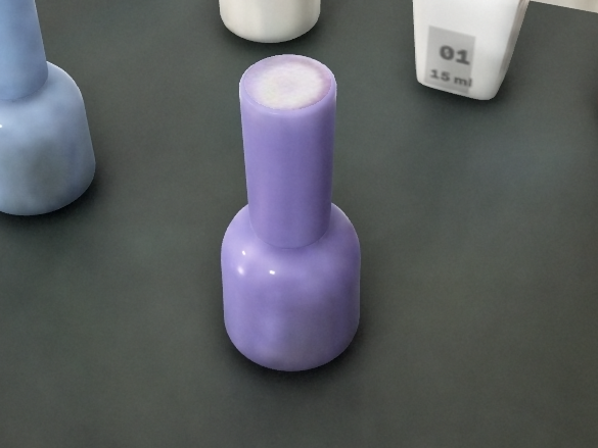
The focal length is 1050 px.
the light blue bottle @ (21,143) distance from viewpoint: 0.24 m
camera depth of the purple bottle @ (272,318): 0.21 m
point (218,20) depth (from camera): 0.32 m
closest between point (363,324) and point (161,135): Point (363,324)
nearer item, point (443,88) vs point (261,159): Point (261,159)
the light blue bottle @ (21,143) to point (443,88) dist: 0.12 m
